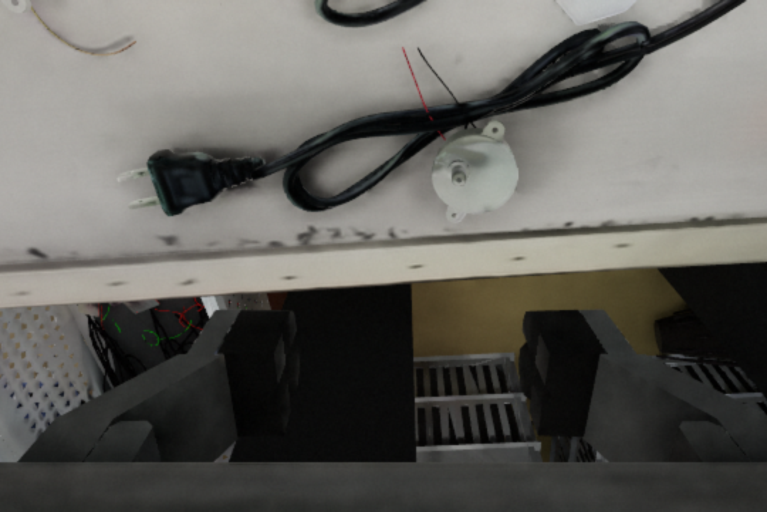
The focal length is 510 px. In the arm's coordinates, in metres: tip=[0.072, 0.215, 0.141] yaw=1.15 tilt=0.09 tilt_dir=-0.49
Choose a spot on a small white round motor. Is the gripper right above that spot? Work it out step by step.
Small white round motor: at (472, 168)
Where the gripper would land: (405, 136)
Error right in the image ≈ 0.026 m
Error up in the image ≈ -0.005 m
Image right, in the arm's axes = (cos(yaw), sin(yaw)) = (cos(1.15), sin(1.15)) = (0.408, 0.913)
Image up, in the arm's axes = (-sin(yaw), cos(yaw)) = (-0.913, 0.408)
Move = error right * image right + error up * image up = 0.026 * (0.408, 0.913) + (-0.005) * (-0.913, 0.408) = (0.015, 0.022) m
Target = tip + move = (0.072, 0.215) + (0.015, 0.022) = (0.087, 0.237) m
Distance to move = sqrt(0.015^2 + 0.022^2) = 0.027 m
Lined up (within 0.02 m)? 0.027 >= 0.02, so no
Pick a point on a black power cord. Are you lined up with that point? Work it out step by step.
Black power cord: at (183, 178)
Where the gripper would land: (405, 136)
Error right in the image ≈ -0.096 m
Error up in the image ≈ -0.014 m
Image right, in the arm's axes = (cos(yaw), sin(yaw)) = (cos(1.15), sin(1.15)) = (0.408, 0.913)
Image up, in the arm's axes = (-sin(yaw), cos(yaw)) = (-0.913, 0.408)
Move = error right * image right + error up * image up = -0.096 * (0.408, 0.913) + (-0.014) * (-0.913, 0.408) = (-0.026, -0.093) m
Target = tip + move = (0.072, 0.215) + (-0.026, -0.093) = (0.046, 0.122) m
Distance to move = sqrt((-0.026)^2 + (-0.093)^2) = 0.097 m
Lined up (within 0.02 m)? 0.097 >= 0.02, so no
